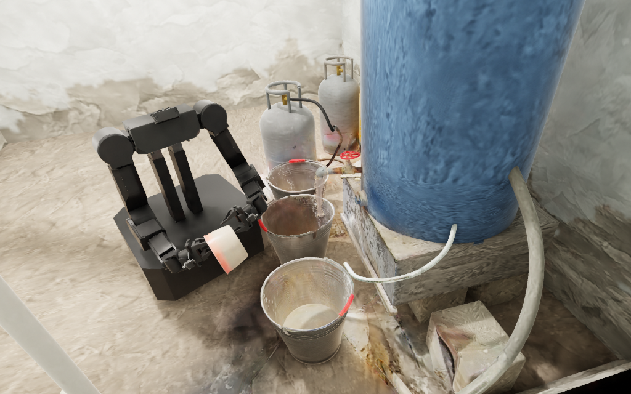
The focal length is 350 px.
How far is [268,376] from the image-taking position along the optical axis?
130.5cm

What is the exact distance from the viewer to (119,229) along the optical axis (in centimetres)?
170.1

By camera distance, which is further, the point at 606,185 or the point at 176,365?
the point at 176,365

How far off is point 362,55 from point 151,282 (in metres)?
1.269

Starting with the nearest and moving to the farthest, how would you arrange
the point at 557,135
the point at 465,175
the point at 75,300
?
the point at 465,175 < the point at 557,135 < the point at 75,300

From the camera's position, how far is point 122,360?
55.06 inches

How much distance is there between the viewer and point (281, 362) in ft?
4.421

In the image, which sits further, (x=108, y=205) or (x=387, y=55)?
(x=108, y=205)

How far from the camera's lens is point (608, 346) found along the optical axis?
4.279 feet

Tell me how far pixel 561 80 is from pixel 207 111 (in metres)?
1.374

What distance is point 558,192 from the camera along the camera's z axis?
4.546 feet

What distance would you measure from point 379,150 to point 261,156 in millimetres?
1765

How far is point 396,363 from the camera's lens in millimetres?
1318

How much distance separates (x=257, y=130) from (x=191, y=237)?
1.792 meters

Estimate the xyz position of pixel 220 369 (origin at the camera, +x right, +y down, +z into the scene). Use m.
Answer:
(-0.367, 0.671, 1.341)

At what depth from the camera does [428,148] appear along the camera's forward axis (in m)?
1.017

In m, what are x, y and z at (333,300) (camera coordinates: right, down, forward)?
(0.072, 0.428, 1.425)
